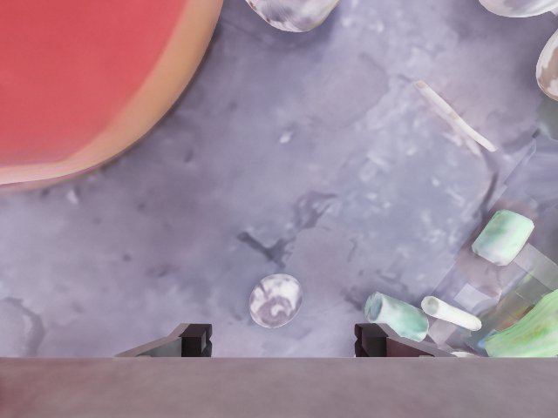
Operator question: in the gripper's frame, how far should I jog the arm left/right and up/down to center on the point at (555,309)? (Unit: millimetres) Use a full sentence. Aligning the claw with the point at (555,309) in the end effector's frame takes 140 millimetres to the right and 12 millimetres up.
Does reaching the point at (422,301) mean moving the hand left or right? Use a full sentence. Relative to my fingers, the point at (422,301) is on my right.
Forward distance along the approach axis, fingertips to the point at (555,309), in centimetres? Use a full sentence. Moving straight along its axis, the tool tip reaches the level of the point at (555,309) after 0.6 centimetres.
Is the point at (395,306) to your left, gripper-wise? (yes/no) No.
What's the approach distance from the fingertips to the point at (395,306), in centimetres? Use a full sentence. The approach depth from the fingertips to the point at (395,306) is about 1.6 centimetres.
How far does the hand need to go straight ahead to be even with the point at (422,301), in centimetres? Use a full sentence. Projected onto the approach axis, the distance from the fingertips to the point at (422,301) comes to 2.9 centimetres.
